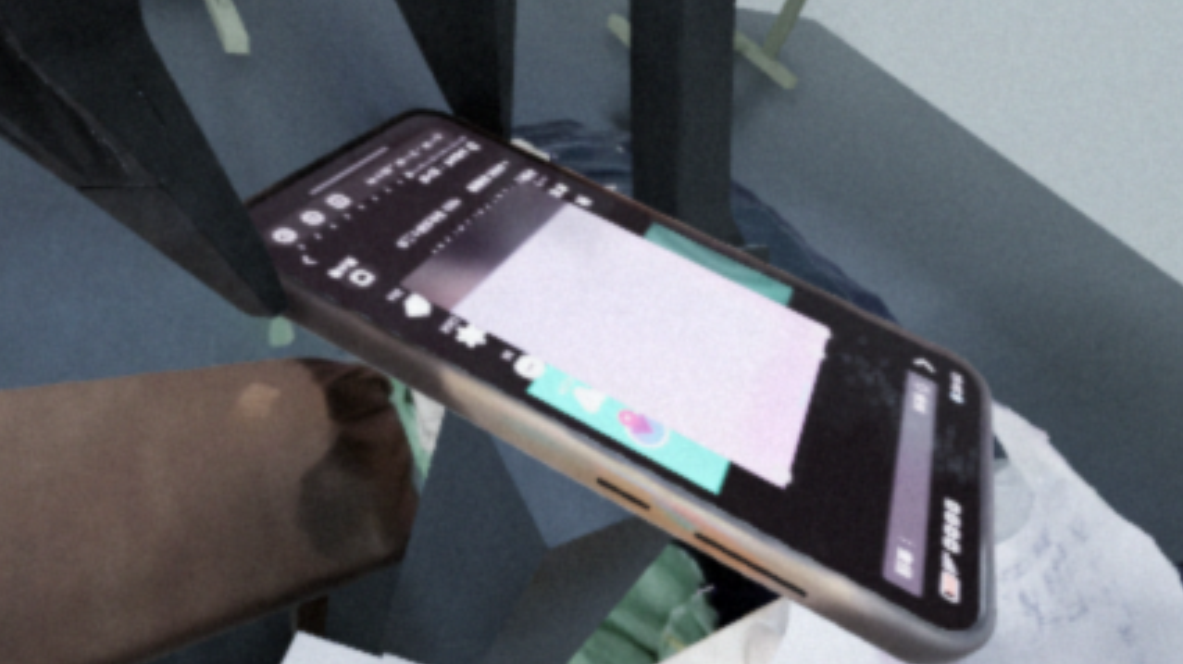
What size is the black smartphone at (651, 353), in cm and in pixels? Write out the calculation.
Actual size ≈ 16.9 cm
Edge pixels: (310, 164), (993, 544)
Size in pixels = √((993 − 310)² + (544 − 164)²) = 782 px
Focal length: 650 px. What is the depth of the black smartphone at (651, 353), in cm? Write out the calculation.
Depth = focal length × actual size ÷ size in pixels = 650 × 16.9 ÷ 782 = 14.0 cm
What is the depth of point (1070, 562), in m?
0.371
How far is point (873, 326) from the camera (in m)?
0.165
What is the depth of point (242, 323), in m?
1.329
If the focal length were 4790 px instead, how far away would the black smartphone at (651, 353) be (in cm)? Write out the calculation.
Depth = focal length × actual size ÷ size in pixels = 4790 × 16.9 ÷ 782 = 103.5 cm
